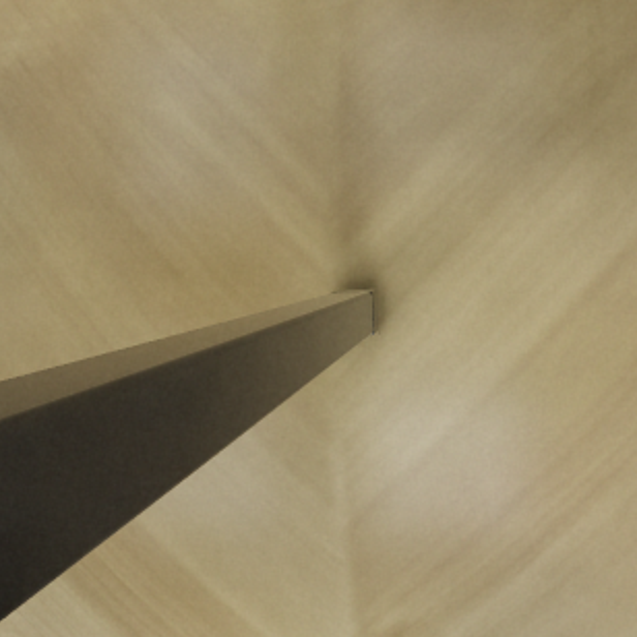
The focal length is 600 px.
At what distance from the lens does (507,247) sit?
0.41 m

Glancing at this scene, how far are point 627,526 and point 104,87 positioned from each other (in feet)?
1.84

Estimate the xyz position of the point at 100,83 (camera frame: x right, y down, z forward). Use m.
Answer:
(-0.195, -0.191, 0.464)

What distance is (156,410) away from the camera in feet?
0.43

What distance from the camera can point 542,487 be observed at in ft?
1.39

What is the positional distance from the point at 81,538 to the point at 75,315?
0.43 m

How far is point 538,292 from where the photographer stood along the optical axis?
1.333 ft

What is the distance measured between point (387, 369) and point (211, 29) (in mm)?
301

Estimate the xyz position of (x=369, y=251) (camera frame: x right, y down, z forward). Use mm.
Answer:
(37, -49, 429)

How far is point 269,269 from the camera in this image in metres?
0.45

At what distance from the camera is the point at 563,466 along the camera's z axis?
417 millimetres

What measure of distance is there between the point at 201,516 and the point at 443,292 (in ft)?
0.91

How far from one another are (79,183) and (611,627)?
1.934 ft

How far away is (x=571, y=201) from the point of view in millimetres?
393

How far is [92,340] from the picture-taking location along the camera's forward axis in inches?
19.28

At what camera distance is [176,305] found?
46.8 cm

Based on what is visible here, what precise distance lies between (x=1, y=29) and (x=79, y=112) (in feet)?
0.48

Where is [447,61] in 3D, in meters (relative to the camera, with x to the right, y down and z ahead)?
(0.090, -0.189, 0.401)
